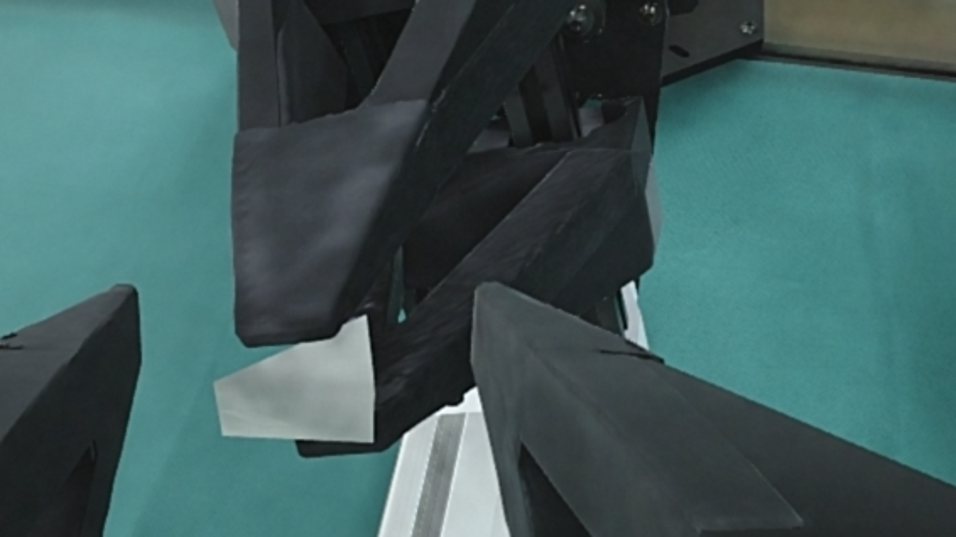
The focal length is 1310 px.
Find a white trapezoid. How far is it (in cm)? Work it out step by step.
Location: (279, 389)
Edges: (216, 395), (373, 378)
Size in the image = sqrt((373 - 216)**2 + (395 - 378)**2) = 158 px
Actual size ~ 2.0 cm
Depth = focal length * actual size / size in the image = 1310 * 2.0 / 158 = 16.6 cm
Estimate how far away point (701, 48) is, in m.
0.594
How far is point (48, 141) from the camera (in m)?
0.600
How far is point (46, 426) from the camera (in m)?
0.117
